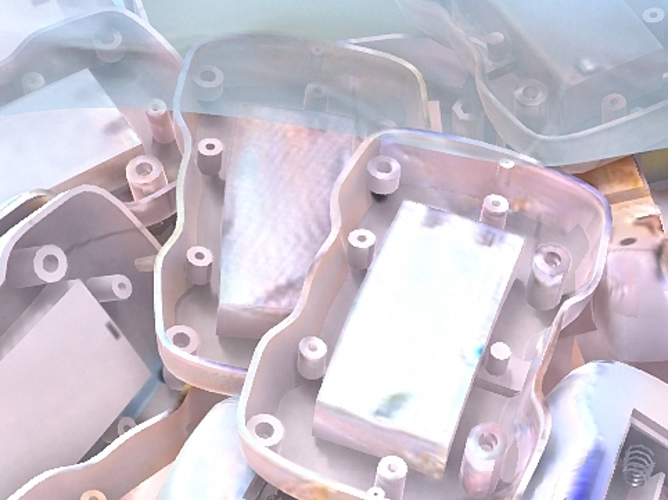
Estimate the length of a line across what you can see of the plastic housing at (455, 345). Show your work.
Real span ≈ 4.9 cm
Edge pixels: (300, 294), (544, 374)
Span in pixels = sqrt((544 - 300)^2 + (374 - 294)^2) = 257 px
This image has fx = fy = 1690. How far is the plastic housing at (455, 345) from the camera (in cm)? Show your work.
Depth = focal length * real span / span in pixels = 1690 * 4.9 / 257 = 32.2 cm
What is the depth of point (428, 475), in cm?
31.8
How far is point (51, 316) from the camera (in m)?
0.340
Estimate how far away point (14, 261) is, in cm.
34.4
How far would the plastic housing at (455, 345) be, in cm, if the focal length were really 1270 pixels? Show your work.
Depth = focal length * real span / span in pixels = 1270 * 4.9 / 257 = 24.2 cm
